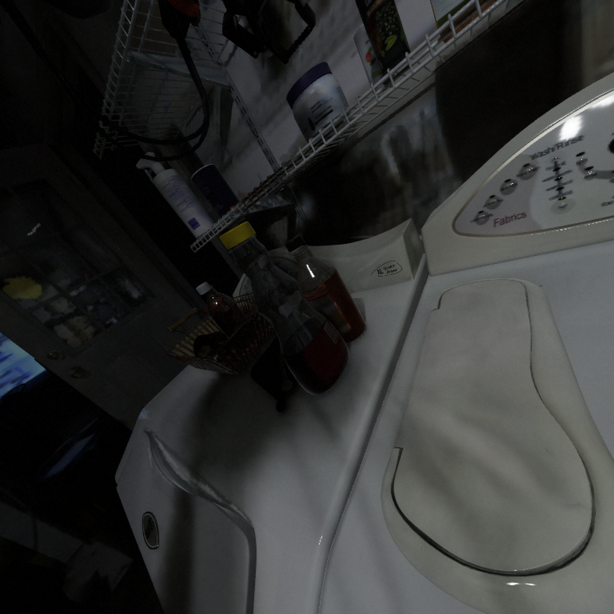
Could you estimate how far the dark blue canister at (x=222, y=199) is from the camera? (in cm) Answer in JSON.
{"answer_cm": 68.6}
Could you estimate how far the surface at (x=57, y=228) is from the camera? (in cm) Answer in JSON.
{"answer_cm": 140.3}
Could you estimate how far the clear bottle at (x=299, y=338) is from the camera? (in cm) Answer in JSON.
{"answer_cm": 30.3}
Could you estimate how far the wire basket at (x=225, y=357) is from the camera? (in cm) Answer in JSON.
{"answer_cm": 46.1}
Could you estimate how far the white panel at (x=460, y=476) is from the camera? (in cm) Answer in JSON.
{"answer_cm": 16.8}
